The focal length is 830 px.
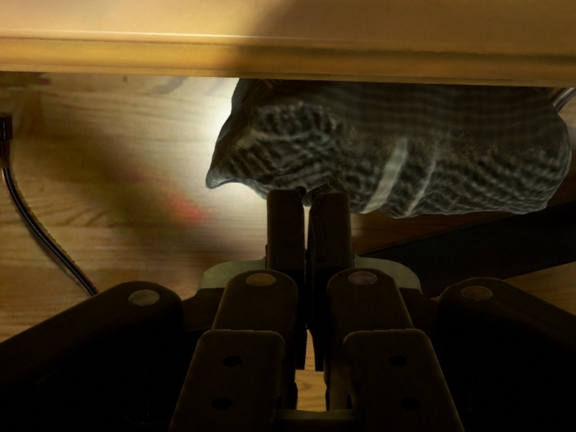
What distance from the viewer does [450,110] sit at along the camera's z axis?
0.225m

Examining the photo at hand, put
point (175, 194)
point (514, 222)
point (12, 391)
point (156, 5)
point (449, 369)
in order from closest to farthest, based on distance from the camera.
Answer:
1. point (12, 391)
2. point (449, 369)
3. point (156, 5)
4. point (514, 222)
5. point (175, 194)

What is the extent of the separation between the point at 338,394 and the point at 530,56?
0.088 metres

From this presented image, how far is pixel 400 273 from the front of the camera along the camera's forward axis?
0.151 m

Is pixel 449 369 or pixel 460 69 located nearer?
pixel 449 369

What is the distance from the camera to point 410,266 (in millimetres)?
1011

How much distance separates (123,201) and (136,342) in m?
0.975

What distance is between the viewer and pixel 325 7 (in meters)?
0.164

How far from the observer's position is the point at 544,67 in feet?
0.570

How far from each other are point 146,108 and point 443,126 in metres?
0.867

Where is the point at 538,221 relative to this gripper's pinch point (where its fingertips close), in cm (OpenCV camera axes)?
(29.8, 0.2, 81.3)

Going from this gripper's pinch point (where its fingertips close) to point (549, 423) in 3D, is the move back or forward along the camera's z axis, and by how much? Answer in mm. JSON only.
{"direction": "back", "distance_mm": 52}

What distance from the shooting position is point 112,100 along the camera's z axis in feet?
3.451

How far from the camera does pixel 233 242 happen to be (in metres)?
1.092

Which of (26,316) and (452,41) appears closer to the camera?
(452,41)

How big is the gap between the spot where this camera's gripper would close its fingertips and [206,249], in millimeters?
919

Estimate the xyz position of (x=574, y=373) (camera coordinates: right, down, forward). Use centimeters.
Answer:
(4.0, 2.2, 11.6)

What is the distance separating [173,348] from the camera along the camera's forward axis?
13.1 centimetres

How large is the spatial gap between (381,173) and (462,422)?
97mm

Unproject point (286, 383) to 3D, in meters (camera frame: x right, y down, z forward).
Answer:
(0.000, 0.024, 0.120)

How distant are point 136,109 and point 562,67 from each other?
0.921m

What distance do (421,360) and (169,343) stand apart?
1.67 inches

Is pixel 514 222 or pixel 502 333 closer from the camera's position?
pixel 502 333

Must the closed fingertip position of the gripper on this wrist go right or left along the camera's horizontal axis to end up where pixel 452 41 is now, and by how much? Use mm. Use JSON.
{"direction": "right", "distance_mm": 29}

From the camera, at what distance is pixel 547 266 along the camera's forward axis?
3.310 ft

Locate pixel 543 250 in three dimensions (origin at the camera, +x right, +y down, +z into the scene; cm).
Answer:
(31.1, 4.1, 100.4)

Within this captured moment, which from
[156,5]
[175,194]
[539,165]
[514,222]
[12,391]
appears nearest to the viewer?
[12,391]
